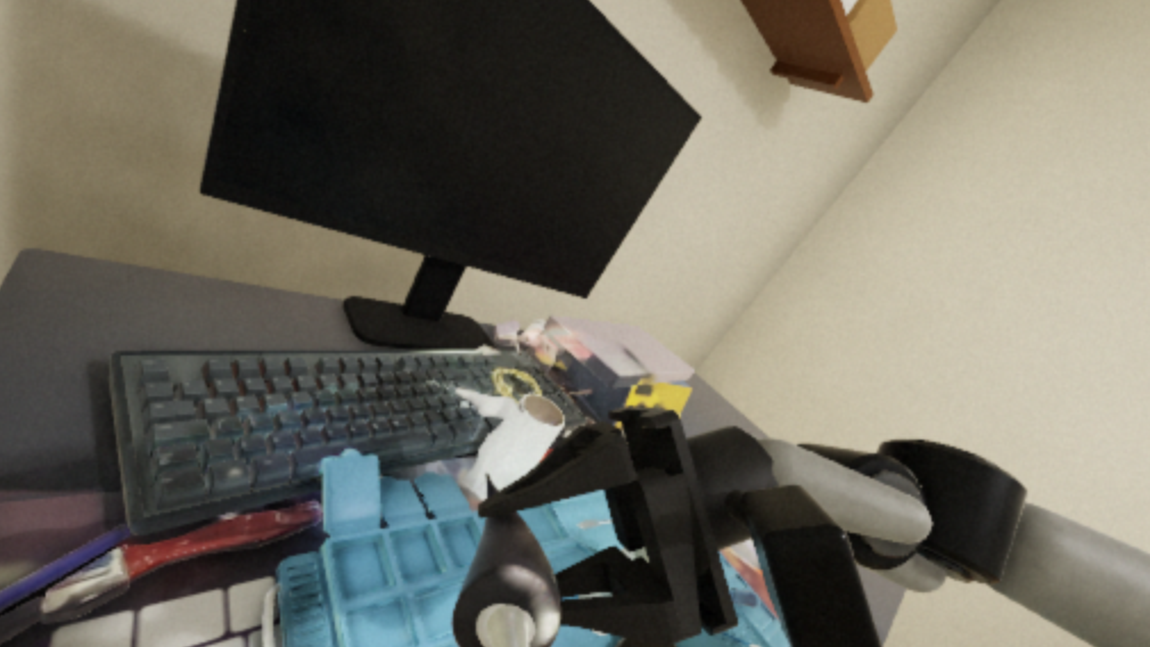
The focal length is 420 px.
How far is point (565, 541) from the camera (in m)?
0.389
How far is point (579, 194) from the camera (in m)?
0.597
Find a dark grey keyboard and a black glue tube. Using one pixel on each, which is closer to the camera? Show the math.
Dark grey keyboard: pixel (171, 452), depth ≈ 25.7 cm
Black glue tube: pixel (490, 584), depth ≈ 14.7 cm
Depths: 14.7 < 25.7
Answer: black glue tube
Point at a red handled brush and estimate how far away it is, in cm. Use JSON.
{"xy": [247, 534], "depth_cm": 26.4}
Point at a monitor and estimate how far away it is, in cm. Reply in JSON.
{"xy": [429, 126], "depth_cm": 44.0}
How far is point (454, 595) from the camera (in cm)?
30.0
